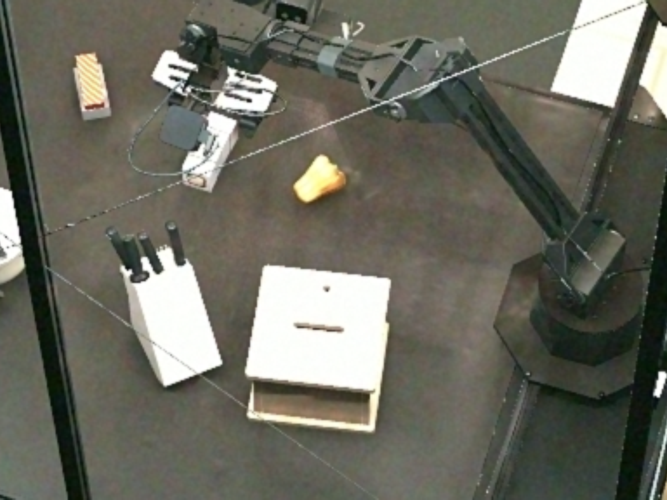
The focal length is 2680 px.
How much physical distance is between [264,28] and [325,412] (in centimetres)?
44.9

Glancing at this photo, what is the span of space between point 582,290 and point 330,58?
0.389 meters

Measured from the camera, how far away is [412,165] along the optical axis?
332.3 centimetres

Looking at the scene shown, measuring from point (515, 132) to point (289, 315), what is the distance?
0.342 m

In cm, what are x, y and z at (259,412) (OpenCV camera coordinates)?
(-8.6, 19.0, 312.9)

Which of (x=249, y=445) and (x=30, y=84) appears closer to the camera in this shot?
(x=249, y=445)

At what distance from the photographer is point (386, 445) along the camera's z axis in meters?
3.120

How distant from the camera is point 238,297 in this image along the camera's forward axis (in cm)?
322.4

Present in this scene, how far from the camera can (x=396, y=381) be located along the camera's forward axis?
3164mm

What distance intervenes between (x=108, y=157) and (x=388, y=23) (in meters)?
1.139

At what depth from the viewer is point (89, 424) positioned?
3.135 meters

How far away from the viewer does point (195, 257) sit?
10.675 ft

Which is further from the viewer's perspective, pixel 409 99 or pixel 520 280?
pixel 520 280

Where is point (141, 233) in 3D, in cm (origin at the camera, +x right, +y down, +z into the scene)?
(-22.0, -1.9, 306.6)

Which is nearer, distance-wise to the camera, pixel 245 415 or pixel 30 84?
pixel 245 415

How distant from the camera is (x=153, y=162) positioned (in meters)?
3.326

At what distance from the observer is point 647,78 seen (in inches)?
170.07
